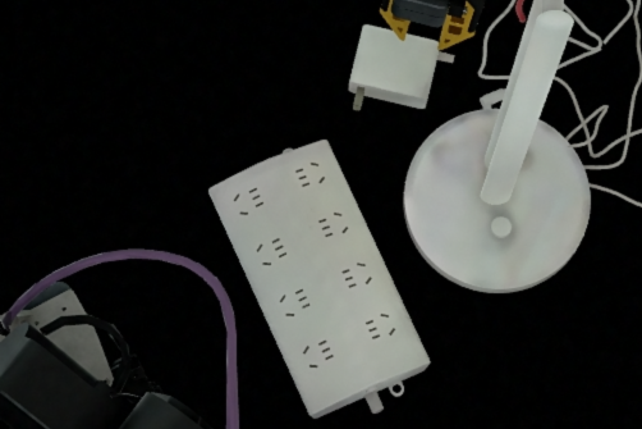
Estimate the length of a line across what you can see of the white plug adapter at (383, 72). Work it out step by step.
Actual size ≈ 6.5 cm
Edges: (353, 65), (430, 83)
Apparent size = sqrt((430 - 353)^2 + (83 - 65)^2) = 79 px
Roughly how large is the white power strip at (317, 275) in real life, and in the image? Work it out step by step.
Actual size ≈ 22.0 cm
Edges: (263, 160), (380, 410)
Apparent size = sqrt((380 - 263)^2 + (410 - 160)^2) = 276 px
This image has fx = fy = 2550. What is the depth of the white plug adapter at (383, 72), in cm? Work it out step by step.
Depth = focal length * actual size / apparent size = 2550 * 6.5 / 79 = 209.8 cm
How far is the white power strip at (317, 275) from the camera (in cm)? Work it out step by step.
Depth = focal length * actual size / apparent size = 2550 * 22.0 / 276 = 203.3 cm
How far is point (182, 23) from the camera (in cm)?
210.1
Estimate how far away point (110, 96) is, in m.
2.082
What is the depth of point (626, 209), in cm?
208.3
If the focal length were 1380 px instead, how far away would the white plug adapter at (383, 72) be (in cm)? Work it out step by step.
Depth = focal length * actual size / apparent size = 1380 * 6.5 / 79 = 113.5 cm
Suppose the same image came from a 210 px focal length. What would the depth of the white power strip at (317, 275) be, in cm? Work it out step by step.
Depth = focal length * actual size / apparent size = 210 * 22.0 / 276 = 16.7 cm
